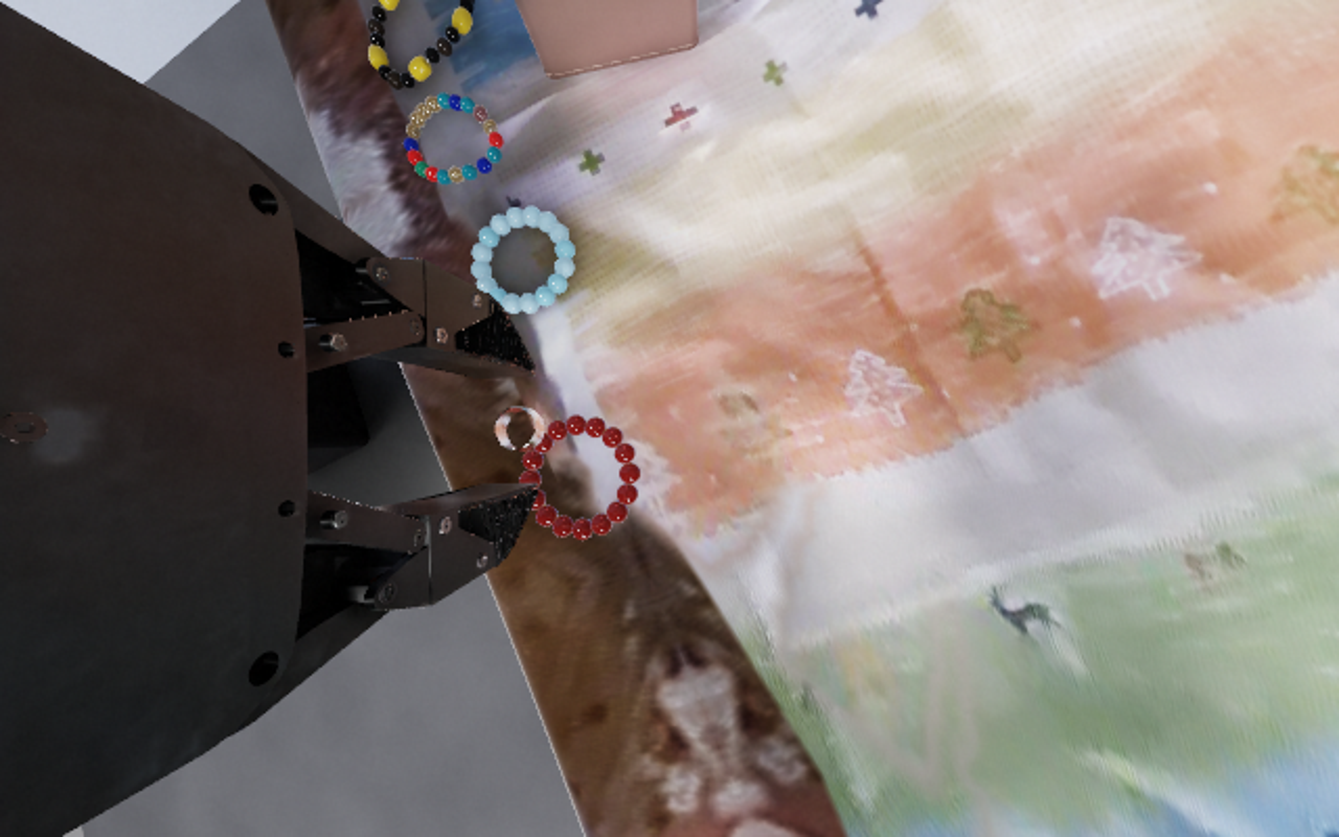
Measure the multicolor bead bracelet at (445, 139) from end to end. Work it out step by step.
Real size: about 6.2 cm
Edge pixels: (408, 156), (491, 120)
Size in pixels = sqrt((491 - 408)^2 + (156 - 120)^2) = 90 px
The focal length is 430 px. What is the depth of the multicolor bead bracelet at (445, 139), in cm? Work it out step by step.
Depth = focal length * real size / size in pixels = 430 * 6.2 / 90 = 29.6 cm
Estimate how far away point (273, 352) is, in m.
0.06
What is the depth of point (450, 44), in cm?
28.6
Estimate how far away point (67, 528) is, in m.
0.04
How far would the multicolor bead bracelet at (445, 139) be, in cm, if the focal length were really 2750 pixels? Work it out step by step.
Depth = focal length * real size / size in pixels = 2750 * 6.2 / 90 = 189.4 cm
